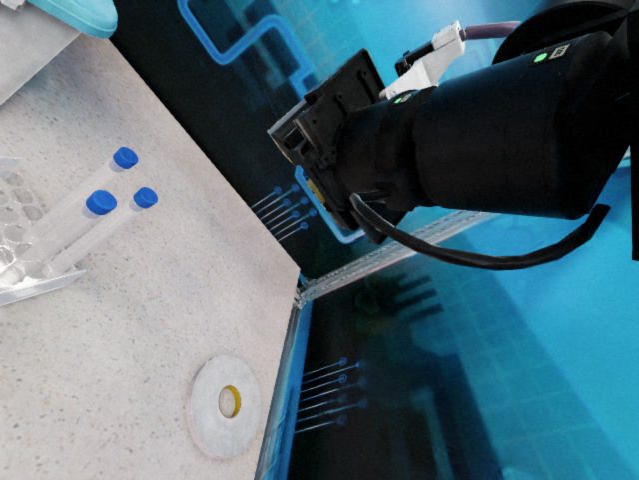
Depth to the spot at pixel x=456, y=330, please. A rough figure will do.

48 centimetres

Depth to the clear test tube at x=80, y=245, please. A rough figure will do.

26 centimetres

Depth to the tape roll at x=212, y=441, please. A rough figure will do.

35 centimetres

Depth to the spot at pixel x=610, y=472, please. A rough figure will do.

27 centimetres

Depth to the spot at pixel x=316, y=304, please. A rough figure will do.

77 centimetres

